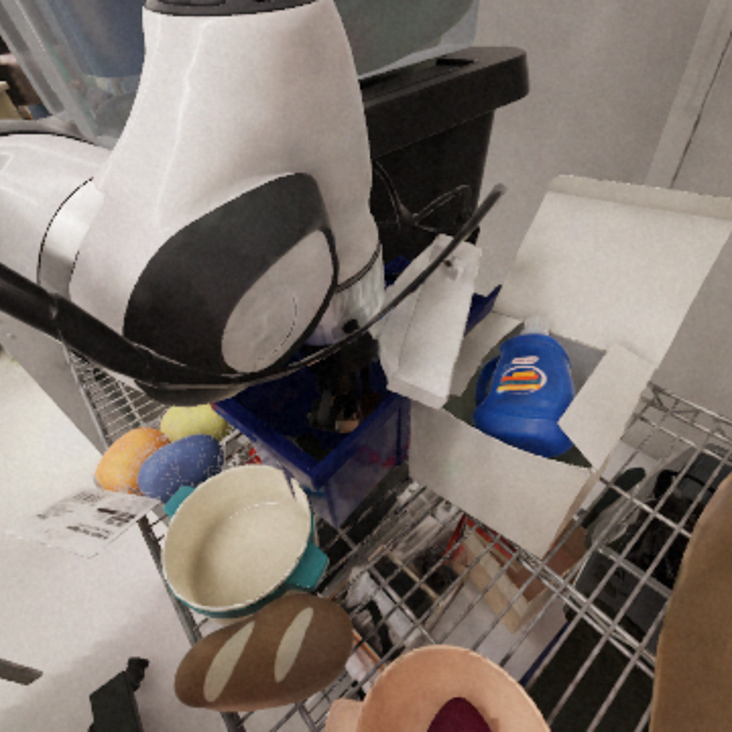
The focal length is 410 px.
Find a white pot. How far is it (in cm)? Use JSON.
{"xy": [212, 543], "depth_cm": 39.5}
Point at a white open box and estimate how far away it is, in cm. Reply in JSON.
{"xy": [590, 289], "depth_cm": 35.0}
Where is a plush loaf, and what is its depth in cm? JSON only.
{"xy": [267, 674], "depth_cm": 26.5}
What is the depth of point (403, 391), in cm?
26.4
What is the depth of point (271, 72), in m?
0.143
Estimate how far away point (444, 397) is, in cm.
25.1
